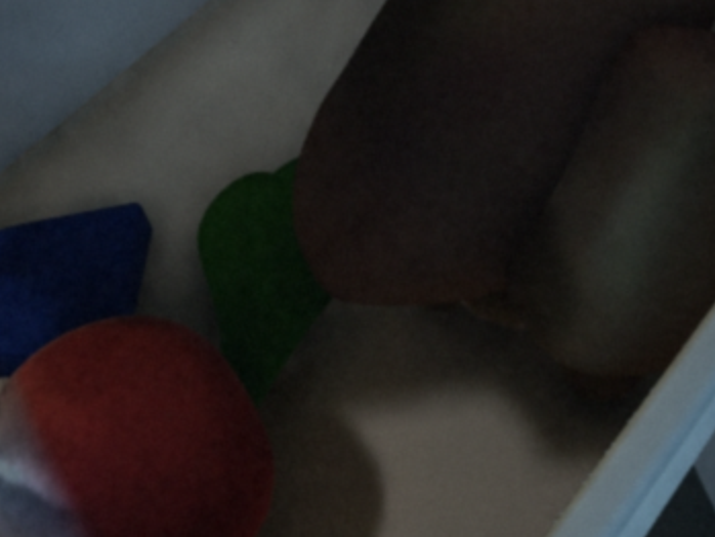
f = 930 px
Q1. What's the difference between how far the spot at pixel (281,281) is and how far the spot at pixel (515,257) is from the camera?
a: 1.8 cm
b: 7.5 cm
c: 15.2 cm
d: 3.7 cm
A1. b

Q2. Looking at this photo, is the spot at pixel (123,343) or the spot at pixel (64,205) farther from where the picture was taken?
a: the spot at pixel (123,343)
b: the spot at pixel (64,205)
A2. b

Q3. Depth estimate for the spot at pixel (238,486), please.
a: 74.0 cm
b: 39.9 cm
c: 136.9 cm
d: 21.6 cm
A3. d

